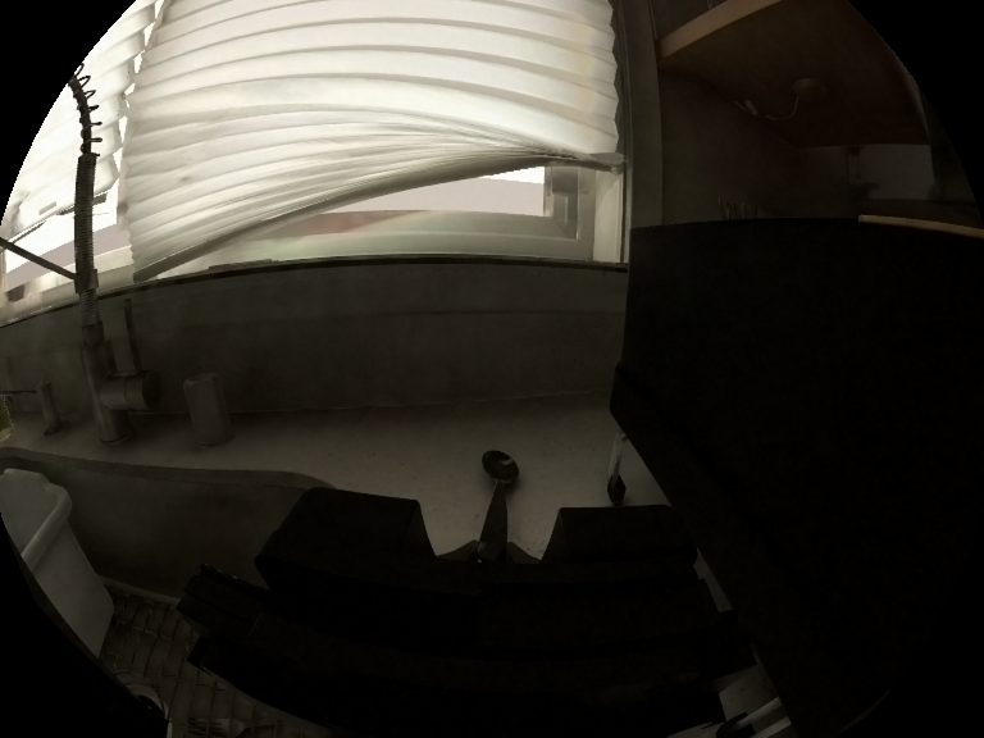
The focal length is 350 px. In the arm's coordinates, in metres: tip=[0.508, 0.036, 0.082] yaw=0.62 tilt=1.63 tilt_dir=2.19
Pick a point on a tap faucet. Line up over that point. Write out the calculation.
Tap faucet: at (117, 431)
Going straight down, the gripper lands at: (488, 600)
Error right in the image ≈ -0.431 m
Error up in the image ≈ 0.064 m
Image right, in the arm's axes = (cos(yaw), sin(yaw)) = (cos(0.62), sin(0.62)) = (0.814, 0.581)
Image up, in the arm's axes = (-sin(yaw), cos(yaw)) = (-0.581, 0.814)
Move = error right × image right + error up × image up = -0.431 × (0.814, 0.581) + 0.064 × (-0.581, 0.814) = (-0.388, -0.198) m
Goal = tip + move = (0.508, 0.036) + (-0.388, -0.198) = (0.120, -0.162) m
Length of the move = √((-0.388)² + (-0.198)²) = 0.436 m
Lined up to begin with (within 0.02 m)? 0.436 ≥ 0.02, so no
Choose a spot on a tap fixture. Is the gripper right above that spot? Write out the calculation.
Tap fixture: at (145, 396)
Going straight down, the gripper lands at: (488, 600)
Error right in the image ≈ -0.366 m
Error up in the image ≈ 0.087 m
Image right, in the arm's axes = (cos(yaw), sin(yaw)) = (cos(0.62), sin(0.62)) = (0.814, 0.581)
Image up, in the arm's axes = (-sin(yaw), cos(yaw)) = (-0.581, 0.814)
Move = error right × image right + error up × image up = -0.366 × (0.814, 0.581) + 0.087 × (-0.581, 0.814) = (-0.348, -0.142) m
Goal = tip + move = (0.508, 0.036) + (-0.348, -0.142) = (0.160, -0.106) m
Length of the move = √((-0.348)² + (-0.142)²) = 0.376 m
Lined up (within 0.02 m)? 0.376 ≥ 0.02, so no
